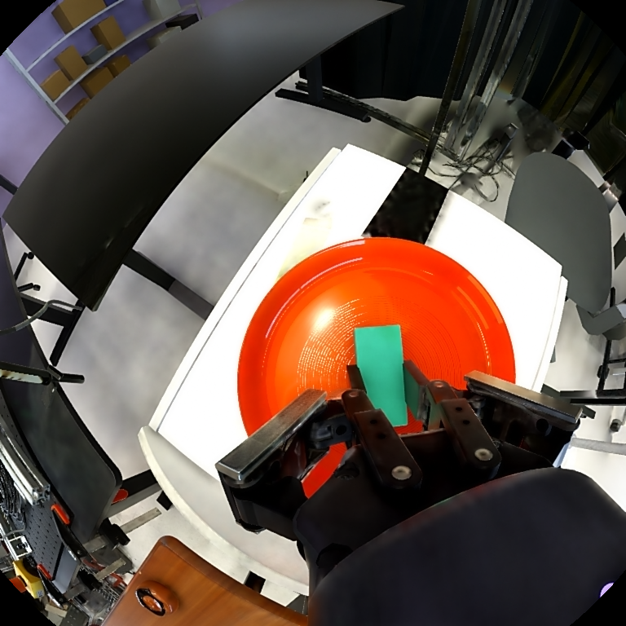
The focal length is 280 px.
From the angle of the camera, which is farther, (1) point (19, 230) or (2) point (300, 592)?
(1) point (19, 230)

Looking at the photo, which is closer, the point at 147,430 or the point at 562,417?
the point at 562,417

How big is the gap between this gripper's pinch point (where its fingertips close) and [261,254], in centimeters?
12.1

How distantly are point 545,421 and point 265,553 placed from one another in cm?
16.2

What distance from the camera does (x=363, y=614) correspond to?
0.022m

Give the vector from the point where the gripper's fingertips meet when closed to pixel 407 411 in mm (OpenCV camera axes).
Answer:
(21, 25, 2)

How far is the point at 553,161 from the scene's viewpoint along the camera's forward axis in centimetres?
64.1

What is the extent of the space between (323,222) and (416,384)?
0.138 meters

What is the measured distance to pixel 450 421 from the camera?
83mm

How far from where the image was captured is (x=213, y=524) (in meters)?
0.123

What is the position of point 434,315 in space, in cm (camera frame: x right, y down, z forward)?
(8.5, 0.2, 18.3)

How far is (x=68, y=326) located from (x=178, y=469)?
1502 mm

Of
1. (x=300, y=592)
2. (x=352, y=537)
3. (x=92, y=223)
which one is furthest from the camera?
(x=92, y=223)

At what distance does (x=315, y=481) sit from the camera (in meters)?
0.160

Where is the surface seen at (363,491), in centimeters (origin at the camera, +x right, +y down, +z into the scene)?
(1.4, 5.0, 6.6)

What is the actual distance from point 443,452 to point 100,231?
53.3cm

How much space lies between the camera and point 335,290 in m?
0.193

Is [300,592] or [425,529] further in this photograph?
[300,592]

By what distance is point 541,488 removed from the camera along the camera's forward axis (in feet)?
0.089

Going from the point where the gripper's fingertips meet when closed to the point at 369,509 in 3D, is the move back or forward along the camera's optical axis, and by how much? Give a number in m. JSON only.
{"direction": "back", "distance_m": 0.107}

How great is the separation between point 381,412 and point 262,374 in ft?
0.339

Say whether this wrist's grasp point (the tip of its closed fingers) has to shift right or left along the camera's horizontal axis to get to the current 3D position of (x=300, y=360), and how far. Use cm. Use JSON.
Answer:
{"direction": "left", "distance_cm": 4.9}

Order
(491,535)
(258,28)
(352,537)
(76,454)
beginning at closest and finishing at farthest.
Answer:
(491,535) < (352,537) < (76,454) < (258,28)

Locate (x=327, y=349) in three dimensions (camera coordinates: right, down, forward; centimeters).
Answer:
(0.9, 2.4, 18.3)

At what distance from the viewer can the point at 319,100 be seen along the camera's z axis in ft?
4.215

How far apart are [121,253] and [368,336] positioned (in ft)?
1.282

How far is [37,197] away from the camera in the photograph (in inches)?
16.96
